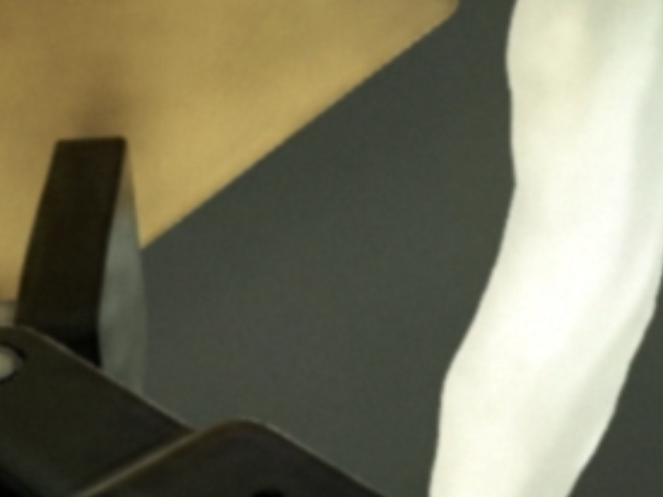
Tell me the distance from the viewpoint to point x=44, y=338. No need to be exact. about 5 inches
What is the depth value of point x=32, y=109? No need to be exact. about 7 inches
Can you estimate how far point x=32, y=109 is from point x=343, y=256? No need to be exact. about 12 inches
